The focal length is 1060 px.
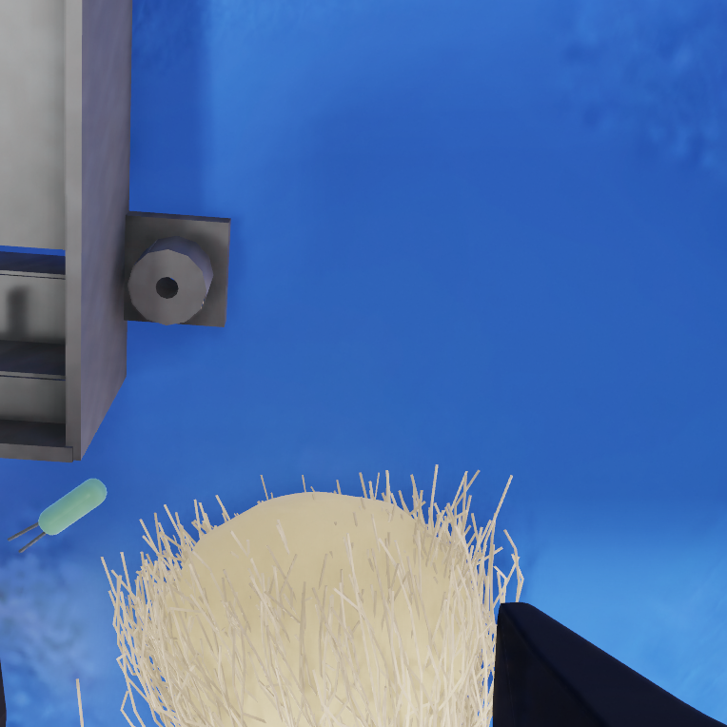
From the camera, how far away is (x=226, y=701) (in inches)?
5.85

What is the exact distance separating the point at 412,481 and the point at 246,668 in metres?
0.035

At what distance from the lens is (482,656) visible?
0.164 metres

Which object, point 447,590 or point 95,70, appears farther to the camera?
point 447,590

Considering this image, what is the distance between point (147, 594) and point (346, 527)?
29mm

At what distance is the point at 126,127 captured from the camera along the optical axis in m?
0.138

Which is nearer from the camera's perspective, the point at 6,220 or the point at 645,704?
the point at 645,704

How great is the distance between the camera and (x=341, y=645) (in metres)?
0.144

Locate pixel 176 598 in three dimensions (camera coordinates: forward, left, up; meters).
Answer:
(0.152, 0.027, -0.033)

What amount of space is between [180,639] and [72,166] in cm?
6.9

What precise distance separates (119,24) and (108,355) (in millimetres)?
42

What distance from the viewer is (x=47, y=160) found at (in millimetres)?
133

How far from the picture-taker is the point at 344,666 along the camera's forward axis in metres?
0.144

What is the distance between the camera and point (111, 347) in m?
0.141

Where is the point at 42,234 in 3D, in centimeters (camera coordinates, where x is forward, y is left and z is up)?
(13.6, 4.2, 1.7)

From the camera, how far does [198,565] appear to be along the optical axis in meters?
0.150

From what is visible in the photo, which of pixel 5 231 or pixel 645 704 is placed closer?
pixel 645 704
